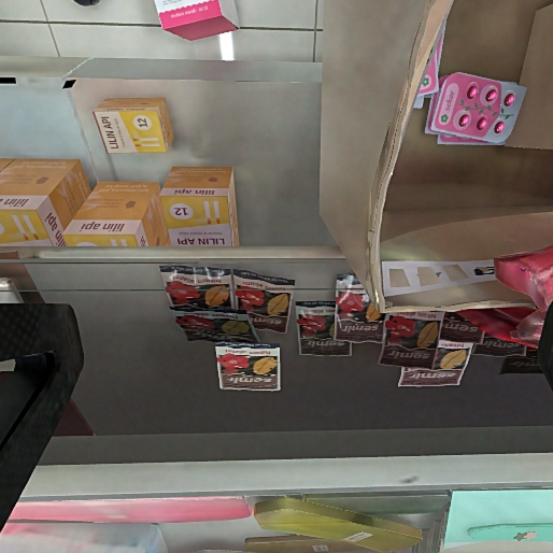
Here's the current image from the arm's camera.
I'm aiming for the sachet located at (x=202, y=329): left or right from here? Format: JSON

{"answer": "left"}

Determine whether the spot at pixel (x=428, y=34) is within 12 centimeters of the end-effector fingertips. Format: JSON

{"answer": false}

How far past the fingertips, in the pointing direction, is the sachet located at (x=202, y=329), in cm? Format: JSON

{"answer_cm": 32.9}

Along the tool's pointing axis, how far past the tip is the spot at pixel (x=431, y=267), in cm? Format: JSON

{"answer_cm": 19.6}

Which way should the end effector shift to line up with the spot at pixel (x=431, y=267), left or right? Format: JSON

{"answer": "right"}

